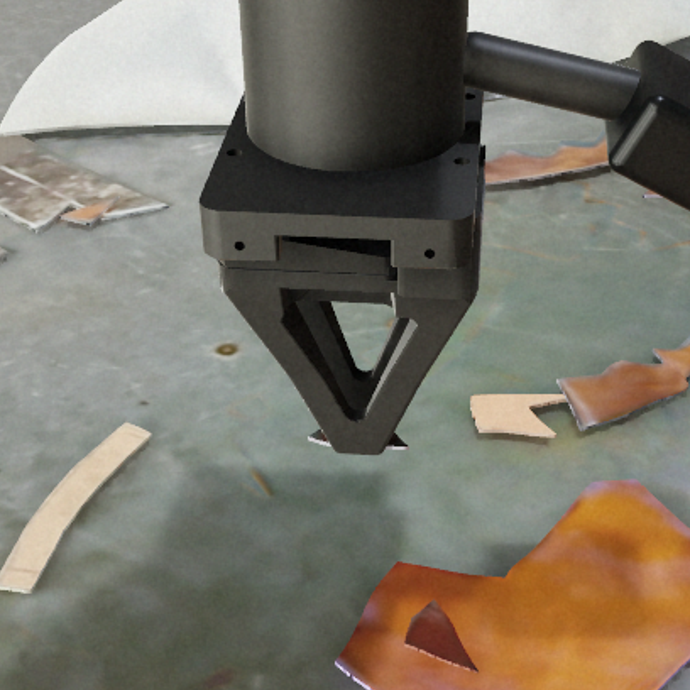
Input: Estimate the camera's range to the spot at pixel (249, 631). Say it as you would aloud.
Output: four hundred fifteen millimetres
Input: As seen in the photo, which lies farther from the camera: the curved tan strip seen at (22, 574) or the small brown leather scrap seen at (633, 381)?
Output: the small brown leather scrap
Input: Is the spot at pixel (452, 318) farther from the camera than the small tan notched leather scrap seen at (521, 416)?
Output: nope
